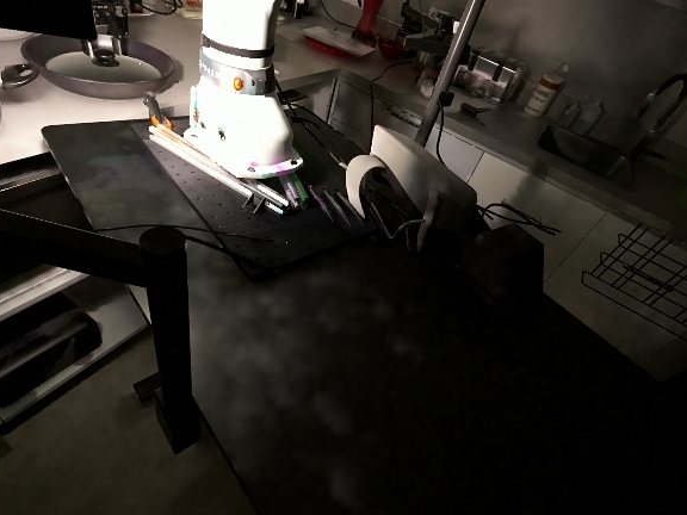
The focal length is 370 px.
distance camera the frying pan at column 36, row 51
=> 0.898 m.
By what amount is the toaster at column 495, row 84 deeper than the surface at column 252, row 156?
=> 0.983 m.
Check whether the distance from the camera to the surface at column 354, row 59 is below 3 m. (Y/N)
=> Y.
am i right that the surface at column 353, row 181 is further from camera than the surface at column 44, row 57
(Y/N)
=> N.
